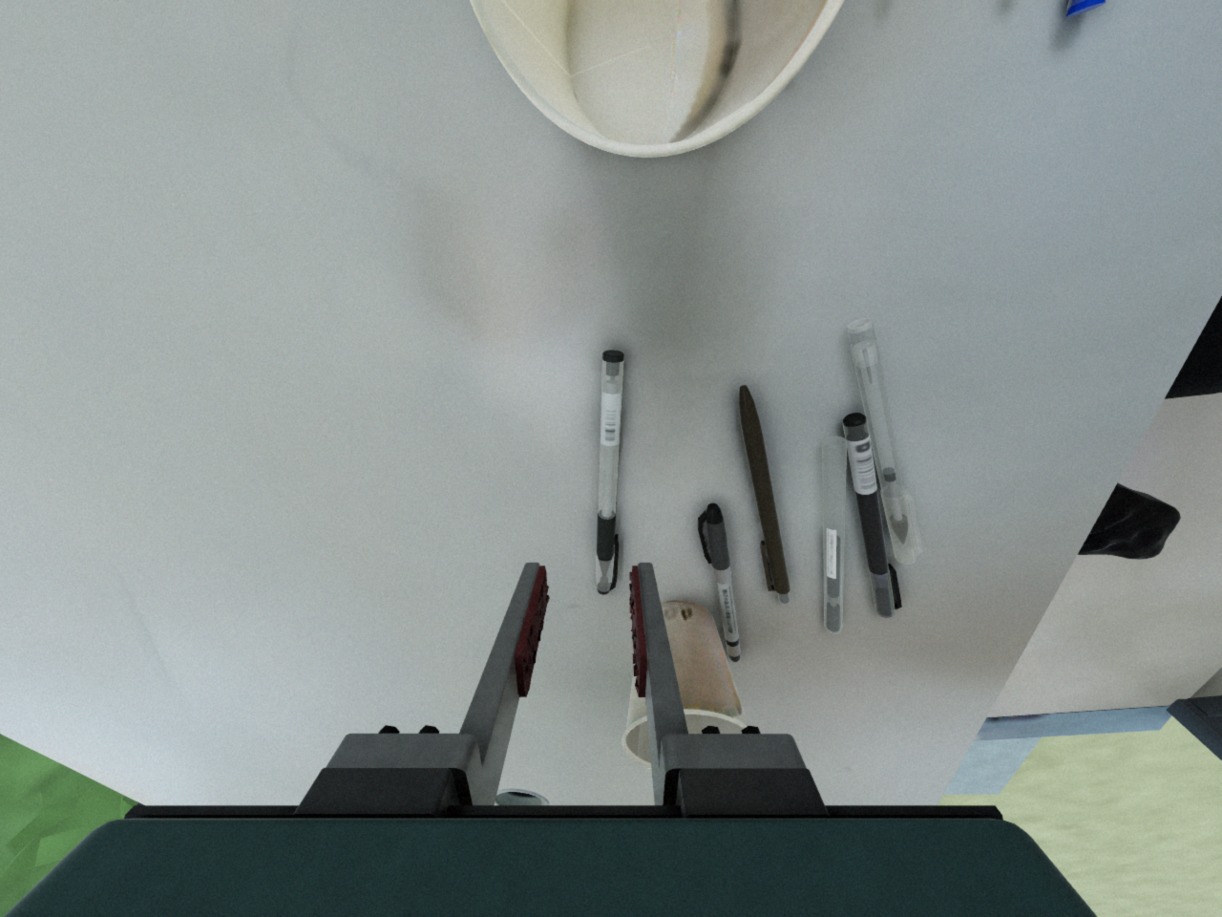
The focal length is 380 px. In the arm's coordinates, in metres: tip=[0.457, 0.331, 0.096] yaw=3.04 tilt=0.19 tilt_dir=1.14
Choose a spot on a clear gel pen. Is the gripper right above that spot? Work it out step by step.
Clear gel pen: pixel (603, 550)
Going straight down, the gripper lands at: (602, 489)
Offset right in the image ≈ 0.000 m
Offset up in the image ≈ -0.042 m
Image right, in the arm's axes = (cos(yaw), sin(yaw)) = (cos(3.04), sin(3.04)) = (-0.995, 0.101)
Image up, in the arm's axes = (-sin(yaw), cos(yaw)) = (-0.101, -0.995)
Move = offset right · image right + offset up · image up = 0.000 · (-0.995, 0.101) + (-0.042) · (-0.101, -0.995) = (0.004, 0.042) m
New position = tip + move = (0.457, 0.331) + (0.004, 0.042) = (0.461, 0.373) m
Distance to move = √(0.004² + 0.042²) = 0.042 m
Lined up (within 0.02 m)? 0.042 ≥ 0.02, so no
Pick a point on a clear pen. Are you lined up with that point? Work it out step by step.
Clear pen: pixel (879, 424)
Going straight down, the gripper lands at: (602, 489)
Offset right in the image ≈ 0.123 m
Offset up in the image ≈ 0.040 m
Image right, in the arm's axes = (cos(yaw), sin(yaw)) = (cos(3.04), sin(3.04)) = (-0.995, 0.101)
Image up, in the arm's axes = (-sin(yaw), cos(yaw)) = (-0.101, -0.995)
Move = offset right · image right + offset up · image up = 0.123 · (-0.995, 0.101) + 0.040 · (-0.101, -0.995) = (-0.126, -0.027) m
New position = tip + move = (0.457, 0.331) + (-0.126, -0.027) = (0.331, 0.304) m
Distance to move = √((-0.126)² + (-0.027)²) = 0.129 m
Lined up (within 0.02 m)? 0.129 ≥ 0.02, so no
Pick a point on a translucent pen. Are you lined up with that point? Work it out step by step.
Translucent pen: pixel (836, 570)
Going straight down, the gripper lands at: (602, 489)
Offset right in the image ≈ 0.131 m
Offset up in the image ≈ -0.049 m
Image right, in the arm's axes = (cos(yaw), sin(yaw)) = (cos(3.04), sin(3.04)) = (-0.995, 0.101)
Image up, in the arm's axes = (-sin(yaw), cos(yaw)) = (-0.101, -0.995)
Move = offset right · image right + offset up · image up = 0.131 · (-0.995, 0.101) + (-0.049) · (-0.101, -0.995) = (-0.125, 0.062) m
New position = tip + move = (0.457, 0.331) + (-0.125, 0.062) = (0.332, 0.393) m
Distance to move = √((-0.125)² + 0.062²) = 0.140 m
Lined up (within 0.02 m)? 0.140 ≥ 0.02, so no
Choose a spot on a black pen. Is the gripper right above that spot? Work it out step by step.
Black pen: pixel (881, 568)
Going straight down, the gripper lands at: (602, 489)
Offset right in the image ≈ 0.154 m
Offset up in the image ≈ -0.047 m
Image right, in the arm's axes = (cos(yaw), sin(yaw)) = (cos(3.04), sin(3.04)) = (-0.995, 0.101)
Image up, in the arm's axes = (-sin(yaw), cos(yaw)) = (-0.101, -0.995)
Move = offset right · image right + offset up · image up = 0.154 · (-0.995, 0.101) + (-0.047) · (-0.101, -0.995) = (-0.148, 0.062) m
New position = tip + move = (0.457, 0.331) + (-0.148, 0.062) = (0.309, 0.393) m
Distance to move = √((-0.148)² + 0.062²) = 0.160 m
Lined up (within 0.02 m)? 0.160 ≥ 0.02, so no
